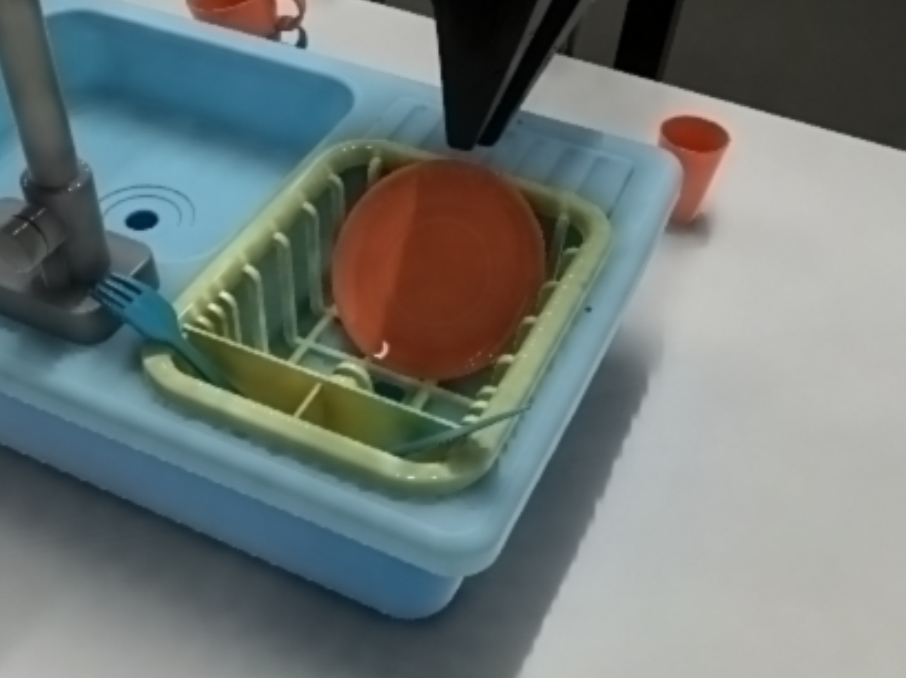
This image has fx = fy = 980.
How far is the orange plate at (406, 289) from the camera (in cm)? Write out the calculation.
True size ~ 9.8 cm
Edge pixels: (438, 160), (438, 378)
Apparent size = 378 - 160 = 218 px
Depth = focal length * true size / apparent size = 980 * 9.8 / 218 = 44.1 cm
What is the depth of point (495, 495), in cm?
33.3
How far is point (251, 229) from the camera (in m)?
0.413
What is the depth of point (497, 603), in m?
0.421
